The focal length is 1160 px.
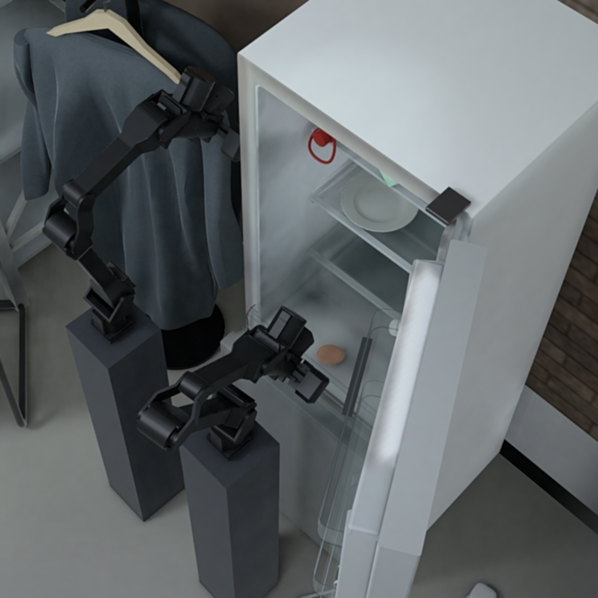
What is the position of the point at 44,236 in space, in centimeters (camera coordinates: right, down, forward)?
(-73.1, -18.0, 332.6)

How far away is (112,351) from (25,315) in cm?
104.7

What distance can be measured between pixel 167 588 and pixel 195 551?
0.787ft

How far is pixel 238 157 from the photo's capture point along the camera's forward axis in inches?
85.04

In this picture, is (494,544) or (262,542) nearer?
(262,542)

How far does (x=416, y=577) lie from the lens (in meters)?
2.949

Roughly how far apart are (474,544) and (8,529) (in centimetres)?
120.6

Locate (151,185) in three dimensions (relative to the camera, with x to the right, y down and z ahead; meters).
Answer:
(-0.328, -0.252, 2.576)

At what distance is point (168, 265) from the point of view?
2793 millimetres

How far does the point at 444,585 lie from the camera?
2939 millimetres

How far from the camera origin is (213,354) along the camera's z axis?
328.8 cm

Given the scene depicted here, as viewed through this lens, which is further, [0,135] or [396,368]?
[0,135]

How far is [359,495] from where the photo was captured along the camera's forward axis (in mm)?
1493

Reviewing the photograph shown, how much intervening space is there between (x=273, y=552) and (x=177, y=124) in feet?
3.730

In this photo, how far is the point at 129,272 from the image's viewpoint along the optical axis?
2.897 m

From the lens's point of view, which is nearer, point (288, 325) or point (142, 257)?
point (288, 325)

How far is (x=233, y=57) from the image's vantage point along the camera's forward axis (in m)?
2.373
